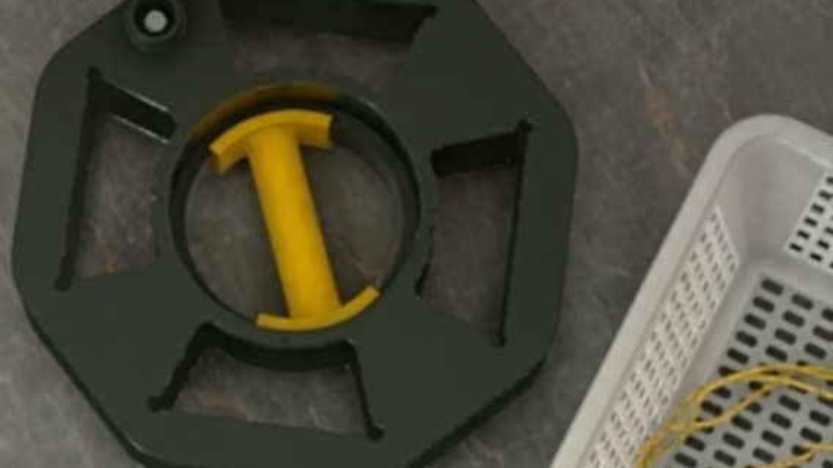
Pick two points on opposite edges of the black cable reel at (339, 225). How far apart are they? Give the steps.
Physical size ≈ 25.8 cm
Opposite edges: (20, 186), (567, 254)
Size in the image = √((567 − 20)² + (254 − 186)²) = 551 px
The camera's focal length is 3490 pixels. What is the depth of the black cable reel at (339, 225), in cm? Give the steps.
Depth = focal length × physical size / size in the image = 3490 × 25.8 / 551 = 163.4 cm
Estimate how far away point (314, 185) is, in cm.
171.6
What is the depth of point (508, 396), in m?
1.679
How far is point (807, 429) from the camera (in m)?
1.677
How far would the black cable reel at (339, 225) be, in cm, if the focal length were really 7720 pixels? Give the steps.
Depth = focal length × physical size / size in the image = 7720 × 25.8 / 551 = 361.5 cm
